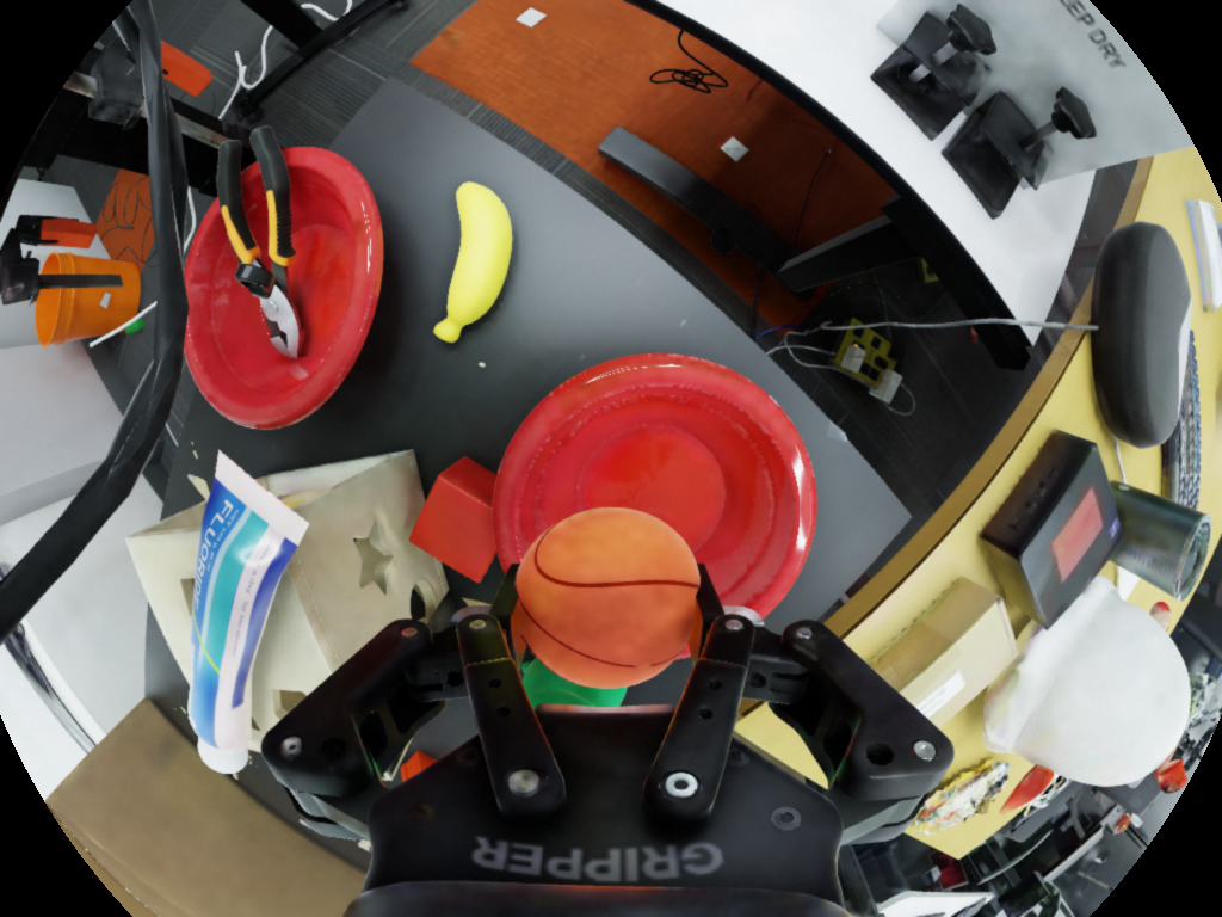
**Does the orange basketball toy at pixel <613, 579> measure wider than 25 millimetres across?
(A) Yes
(B) No**
(A) Yes

**Okay, the pliers at pixel <272, 176> versus the black box at pixel <1054, 504>: which one's closer to the camera?
(A) the pliers
(B) the black box**
(A) the pliers

**From where this photo was taken, how far away is the toothpaste tube at pixel <228, 588>?
(A) 122 millimetres
(B) 446 millimetres
(C) 853 millimetres
(D) 233 millimetres**
(A) 122 millimetres

**Estimate the camera's range to the orange basketball toy at pixel <613, 579>.
(A) 272 millimetres
(B) 120 millimetres
(C) 80 millimetres
(D) 181 millimetres**
(B) 120 millimetres

